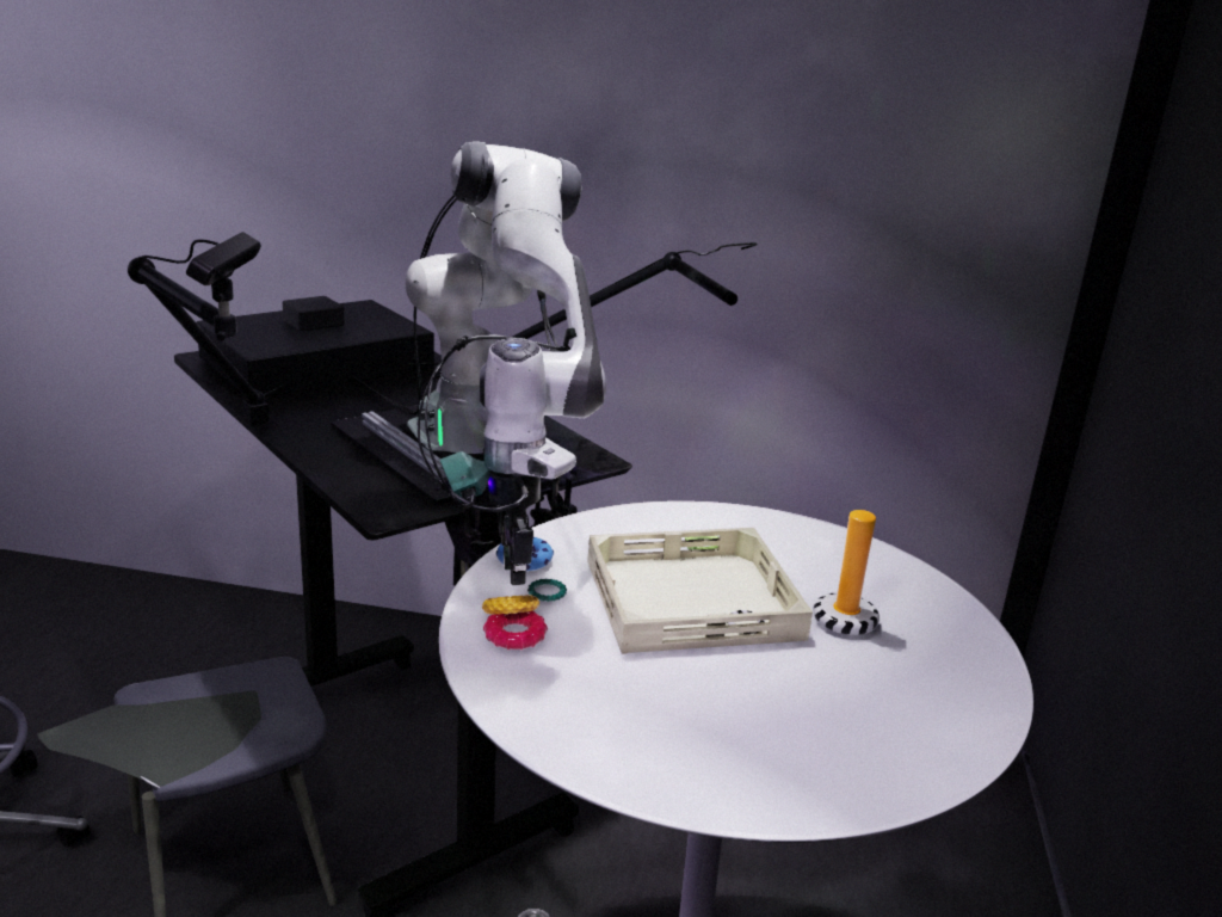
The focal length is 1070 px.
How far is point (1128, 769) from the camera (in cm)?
232.0
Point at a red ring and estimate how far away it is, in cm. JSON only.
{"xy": [537, 621], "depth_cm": 163.0}
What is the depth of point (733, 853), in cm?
269.9
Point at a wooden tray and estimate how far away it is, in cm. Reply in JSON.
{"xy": [711, 583], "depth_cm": 181.1}
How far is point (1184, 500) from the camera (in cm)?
221.0
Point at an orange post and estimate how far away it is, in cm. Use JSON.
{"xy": [837, 610], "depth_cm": 171.0}
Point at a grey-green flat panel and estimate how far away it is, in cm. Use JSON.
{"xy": [149, 746], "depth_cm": 225.0}
